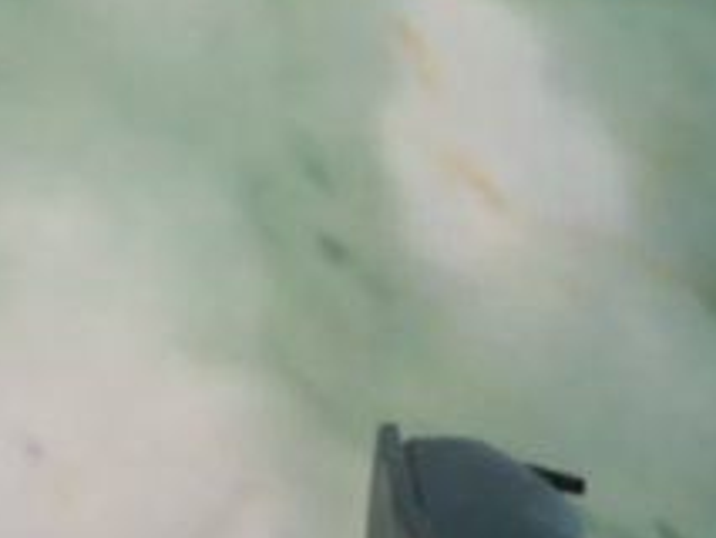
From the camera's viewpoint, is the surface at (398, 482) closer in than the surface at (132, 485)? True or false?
True
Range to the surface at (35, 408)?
17.5cm
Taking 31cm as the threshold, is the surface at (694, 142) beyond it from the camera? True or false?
False
